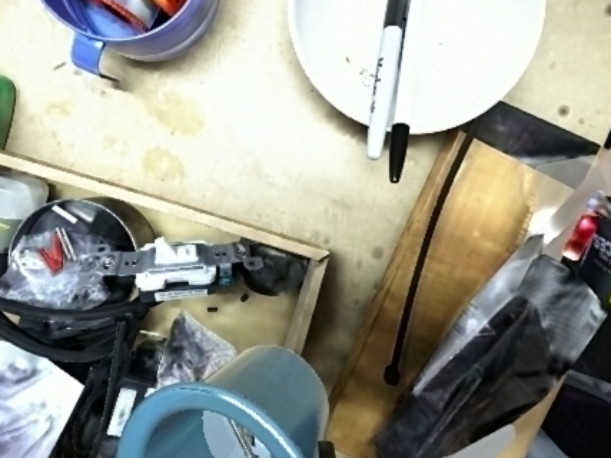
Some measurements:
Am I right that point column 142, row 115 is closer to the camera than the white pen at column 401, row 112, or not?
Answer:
no
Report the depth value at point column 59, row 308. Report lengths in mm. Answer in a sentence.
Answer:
From the viewpoint of this photo, point column 59, row 308 is 212mm away.
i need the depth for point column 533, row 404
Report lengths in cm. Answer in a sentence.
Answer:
The camera sees point column 533, row 404 at a depth of 20.4cm.
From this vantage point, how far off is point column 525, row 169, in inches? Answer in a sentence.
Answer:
In this image, the depth of point column 525, row 169 is roughly 9.0in.
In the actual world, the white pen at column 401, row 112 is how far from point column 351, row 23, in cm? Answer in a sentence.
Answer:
The real-world distance between the white pen at column 401, row 112 and point column 351, row 23 is approximately 8.6cm.
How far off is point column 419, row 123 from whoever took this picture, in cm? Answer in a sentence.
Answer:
Point column 419, row 123 has a depth from the camera of 20.3cm.
